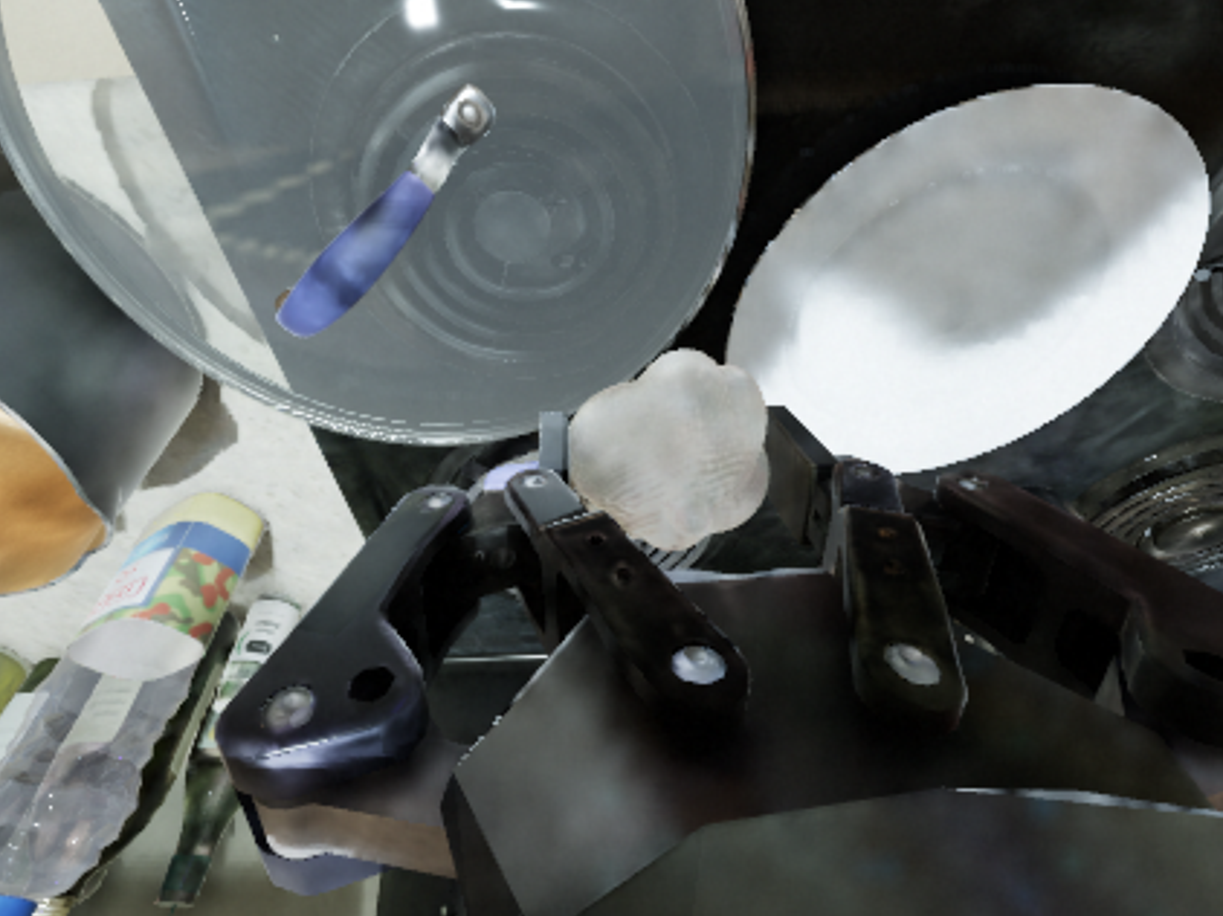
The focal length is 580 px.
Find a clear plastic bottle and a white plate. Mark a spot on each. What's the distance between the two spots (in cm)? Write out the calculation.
Clear plastic bottle: at (123, 668), depth ≈ 35.7 cm
White plate: at (896, 326), depth ≈ 31.3 cm
Offset across the image ≈ 49.6 cm
Depth offset = 35.7 − 31.3 = 4.4 cm
Straight-line distance = √(offset across the image² + depth offset²) = √(49.6² + 4.4²) = 49.8 cm
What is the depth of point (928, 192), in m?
0.265
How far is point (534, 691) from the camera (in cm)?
7.4
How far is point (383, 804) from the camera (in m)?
0.067
